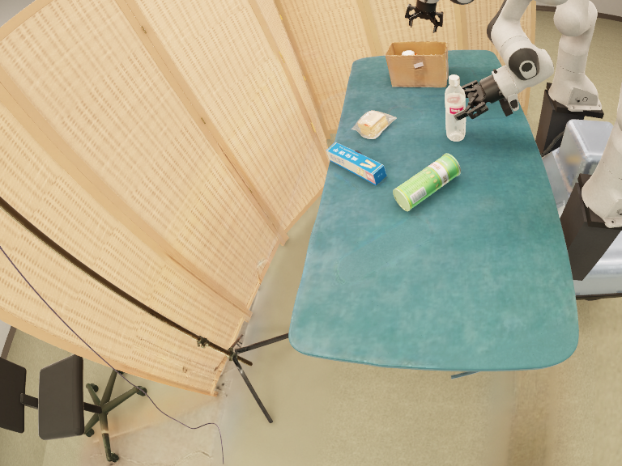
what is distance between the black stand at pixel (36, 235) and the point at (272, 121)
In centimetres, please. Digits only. 114.8
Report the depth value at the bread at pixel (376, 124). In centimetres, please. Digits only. 102.3
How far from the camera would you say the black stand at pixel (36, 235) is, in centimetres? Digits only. 57.7
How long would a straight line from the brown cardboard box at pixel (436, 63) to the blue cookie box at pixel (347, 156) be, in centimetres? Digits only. 53.6
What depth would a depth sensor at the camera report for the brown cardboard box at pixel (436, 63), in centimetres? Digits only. 102.3
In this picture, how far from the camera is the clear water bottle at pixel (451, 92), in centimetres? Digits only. 79.1
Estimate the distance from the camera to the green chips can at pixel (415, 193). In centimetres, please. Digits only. 79.2
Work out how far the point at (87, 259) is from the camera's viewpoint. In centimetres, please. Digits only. 85.0
